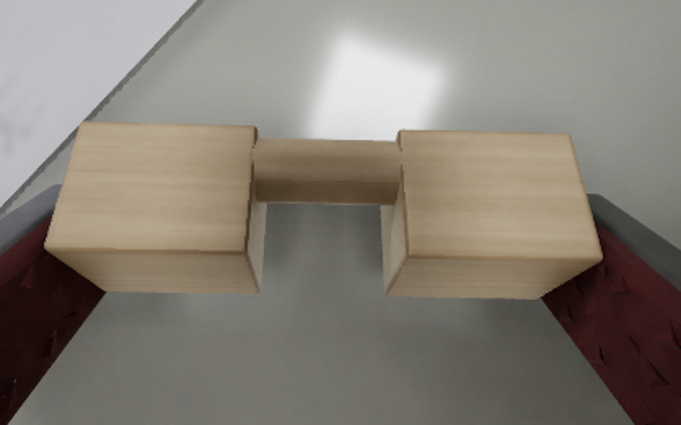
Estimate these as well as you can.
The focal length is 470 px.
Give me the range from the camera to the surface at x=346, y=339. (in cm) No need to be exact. 11
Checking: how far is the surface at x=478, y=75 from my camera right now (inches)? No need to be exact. 4
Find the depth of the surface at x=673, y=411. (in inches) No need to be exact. 2
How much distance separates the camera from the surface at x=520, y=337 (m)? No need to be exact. 0.11
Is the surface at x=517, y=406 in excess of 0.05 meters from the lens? Yes.
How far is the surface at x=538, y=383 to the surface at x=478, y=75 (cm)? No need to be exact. 7
